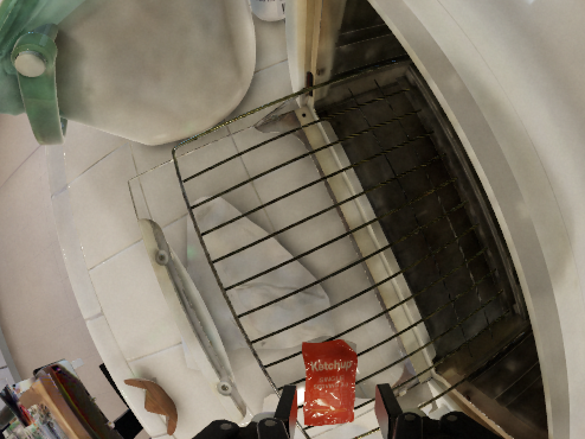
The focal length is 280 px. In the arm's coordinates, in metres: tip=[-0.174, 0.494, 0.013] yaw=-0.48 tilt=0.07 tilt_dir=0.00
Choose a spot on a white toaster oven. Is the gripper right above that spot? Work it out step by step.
White toaster oven: pixel (457, 254)
Where the gripper would land: (332, 376)
Error right in the picture ≈ 0.122 m
Error up in the picture ≈ 0.080 m
Picture right, in the arm's axes = (cos(yaw), sin(yaw)) = (cos(-0.48), sin(-0.48)) = (0.887, -0.462)
Picture up, in the arm's axes = (-sin(yaw), cos(yaw)) = (0.462, 0.887)
Move = error right * picture right + error up * picture up = 0.122 * (0.887, -0.462) + 0.080 * (0.462, 0.887) = (0.145, 0.015) m
New position = tip + move = (-0.174, 0.494) + (0.145, 0.015) = (-0.029, 0.509) m
Distance to move = sqrt(0.145^2 + 0.015^2) = 0.146 m
Lined up (within 0.02 m)? 0.146 >= 0.02, so no
